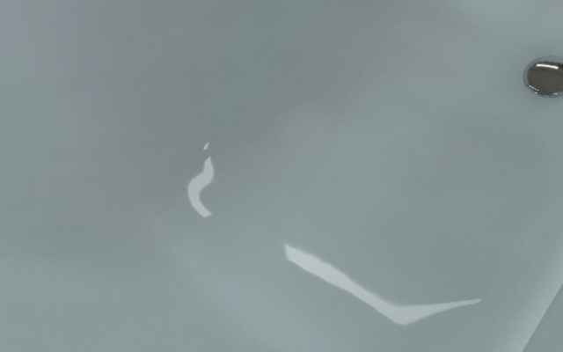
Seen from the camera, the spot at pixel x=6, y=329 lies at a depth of 55.5 cm.
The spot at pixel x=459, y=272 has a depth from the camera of 79.1 cm.
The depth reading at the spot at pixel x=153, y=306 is 70.8 cm.
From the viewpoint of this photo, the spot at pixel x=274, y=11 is 99.3 cm away.
